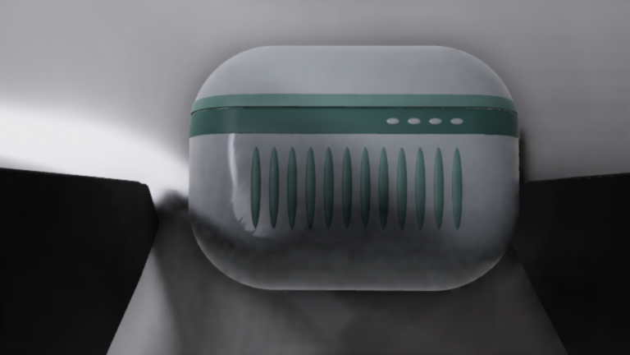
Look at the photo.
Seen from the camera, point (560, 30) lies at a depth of 94 mm.
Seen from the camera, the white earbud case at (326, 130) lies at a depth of 75 mm.
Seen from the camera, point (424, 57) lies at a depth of 78 mm.
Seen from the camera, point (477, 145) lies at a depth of 75 mm.
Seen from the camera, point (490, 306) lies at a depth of 96 mm.
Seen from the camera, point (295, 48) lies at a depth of 81 mm.
